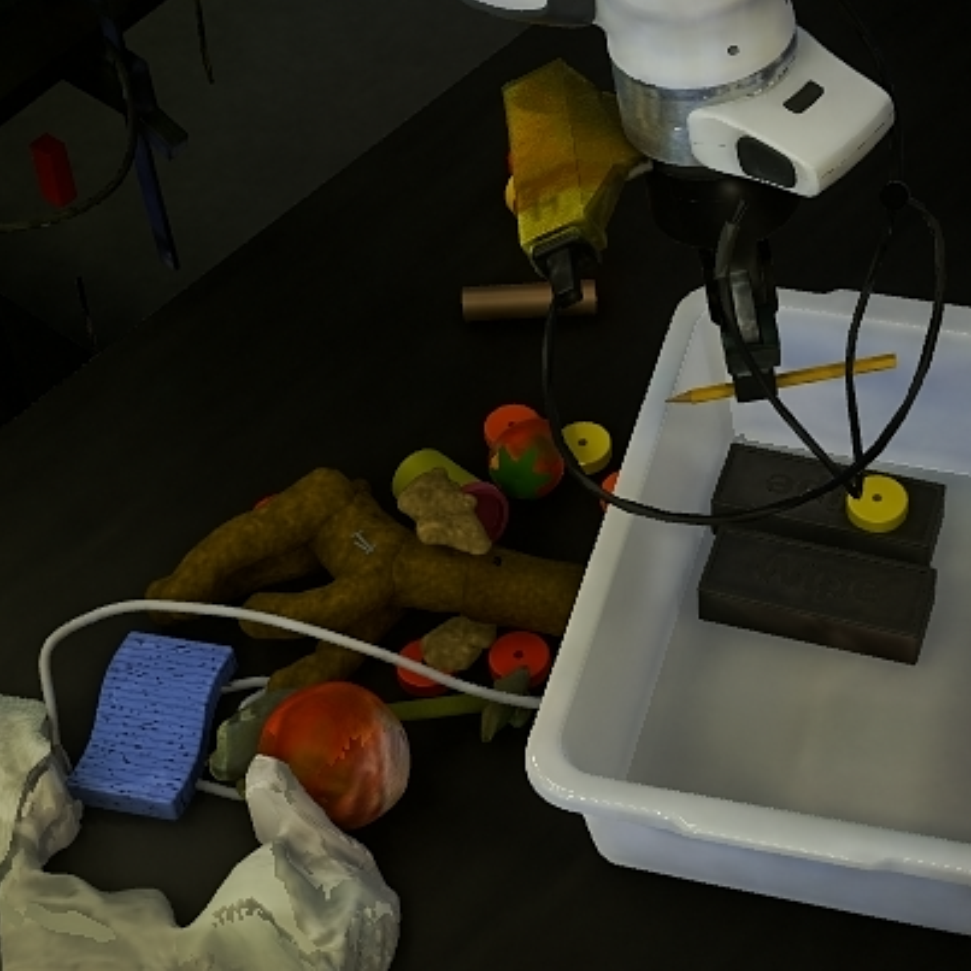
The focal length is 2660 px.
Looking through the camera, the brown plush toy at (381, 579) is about 5 ft away.
